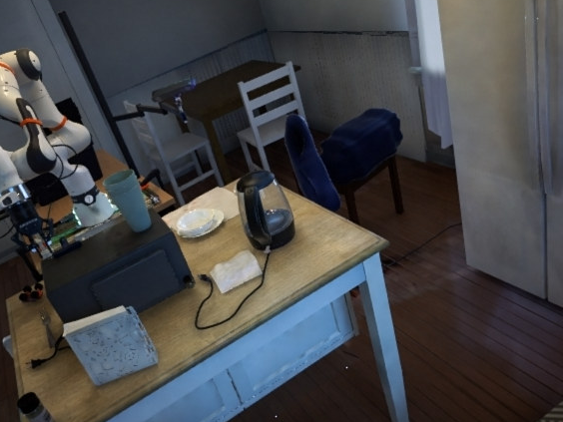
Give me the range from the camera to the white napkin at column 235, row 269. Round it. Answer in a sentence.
I'd say 1.5 metres.
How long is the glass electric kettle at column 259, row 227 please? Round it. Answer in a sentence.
That's around 0.2 metres.
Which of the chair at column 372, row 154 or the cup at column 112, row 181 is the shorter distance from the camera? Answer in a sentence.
The cup is in front.
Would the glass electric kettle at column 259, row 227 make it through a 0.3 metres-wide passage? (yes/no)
Yes.
